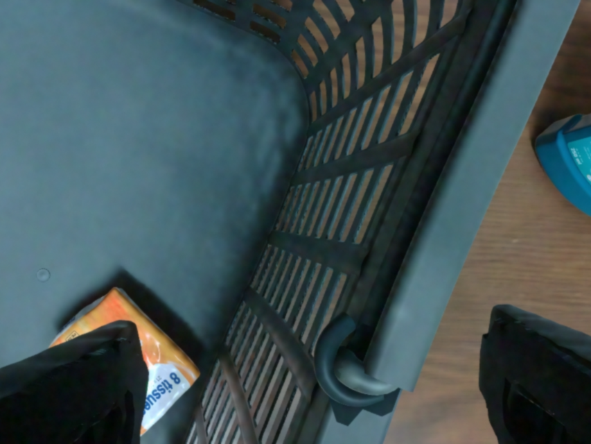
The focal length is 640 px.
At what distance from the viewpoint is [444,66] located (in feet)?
0.578

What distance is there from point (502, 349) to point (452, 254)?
5.8cm

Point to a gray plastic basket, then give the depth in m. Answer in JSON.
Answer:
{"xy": [133, 113], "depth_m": 0.389}

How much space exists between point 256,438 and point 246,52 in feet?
0.822

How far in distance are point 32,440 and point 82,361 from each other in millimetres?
13

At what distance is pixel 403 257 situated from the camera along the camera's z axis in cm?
15.5

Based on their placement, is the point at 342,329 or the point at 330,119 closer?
the point at 342,329

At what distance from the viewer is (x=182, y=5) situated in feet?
1.248

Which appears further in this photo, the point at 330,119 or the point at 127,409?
the point at 330,119

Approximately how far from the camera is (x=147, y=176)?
1.277 feet

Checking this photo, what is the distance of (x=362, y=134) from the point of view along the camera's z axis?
0.248 metres

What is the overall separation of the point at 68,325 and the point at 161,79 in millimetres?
154

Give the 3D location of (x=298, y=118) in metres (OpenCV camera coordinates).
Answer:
(0.002, -0.064, 0.394)

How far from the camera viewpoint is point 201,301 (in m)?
0.391

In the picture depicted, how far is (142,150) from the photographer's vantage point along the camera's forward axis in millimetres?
389

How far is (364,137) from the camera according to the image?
0.799ft

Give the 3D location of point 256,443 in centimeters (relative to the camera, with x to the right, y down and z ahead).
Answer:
(-1.3, 7.4, 21.5)

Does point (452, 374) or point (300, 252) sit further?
point (452, 374)
